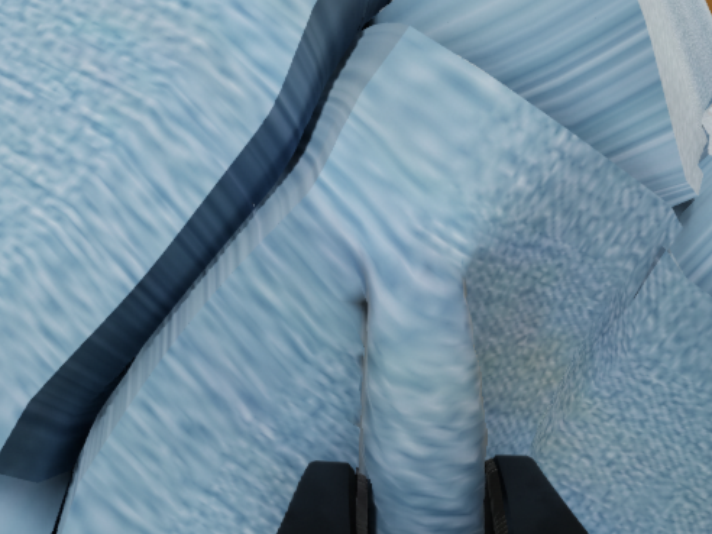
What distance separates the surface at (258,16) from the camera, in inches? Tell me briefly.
3.8 inches, roughly.
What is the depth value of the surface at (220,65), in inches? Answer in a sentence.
It's roughly 3.8 inches from the lens.
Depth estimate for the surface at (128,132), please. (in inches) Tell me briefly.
Estimated at 3.8 inches.
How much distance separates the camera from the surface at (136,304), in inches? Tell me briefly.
3.8 inches from the camera.
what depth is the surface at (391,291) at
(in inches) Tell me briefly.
Approximately 3.2 inches.
